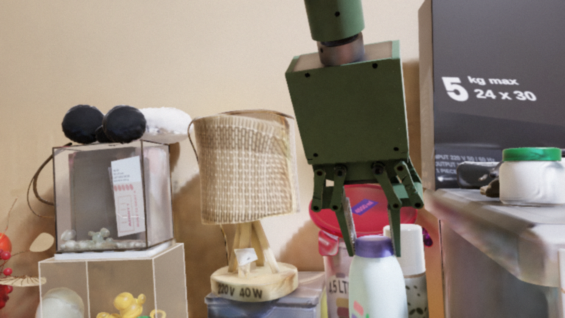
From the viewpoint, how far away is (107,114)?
62.3 centimetres

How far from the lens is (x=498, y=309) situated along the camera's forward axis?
0.37 m

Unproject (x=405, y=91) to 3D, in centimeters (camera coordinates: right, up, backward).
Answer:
(22.0, 12.0, -73.1)

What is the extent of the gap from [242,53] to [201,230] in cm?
35.0

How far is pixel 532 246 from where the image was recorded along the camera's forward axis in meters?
0.25

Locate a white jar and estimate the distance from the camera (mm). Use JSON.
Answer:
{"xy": [515, 182], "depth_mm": 346}

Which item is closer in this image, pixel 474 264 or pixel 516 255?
pixel 516 255

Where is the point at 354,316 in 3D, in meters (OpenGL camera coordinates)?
(0.079, -0.172, -0.447)

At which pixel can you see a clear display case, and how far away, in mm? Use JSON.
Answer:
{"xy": [94, 210], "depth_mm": 641}

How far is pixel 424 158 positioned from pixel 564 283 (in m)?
0.42

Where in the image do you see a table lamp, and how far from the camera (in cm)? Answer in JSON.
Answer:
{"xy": [233, 154], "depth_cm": 57.0}

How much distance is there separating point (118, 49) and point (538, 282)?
0.81 m

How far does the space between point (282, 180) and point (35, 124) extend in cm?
59.0

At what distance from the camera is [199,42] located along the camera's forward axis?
80.0 cm

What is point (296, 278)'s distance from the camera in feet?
2.08

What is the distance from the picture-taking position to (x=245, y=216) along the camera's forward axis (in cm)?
56.7

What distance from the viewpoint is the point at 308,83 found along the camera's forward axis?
1.105 ft

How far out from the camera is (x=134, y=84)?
0.82 meters

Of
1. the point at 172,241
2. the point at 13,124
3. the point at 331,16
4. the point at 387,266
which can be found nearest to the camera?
the point at 331,16

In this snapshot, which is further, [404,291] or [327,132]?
[404,291]
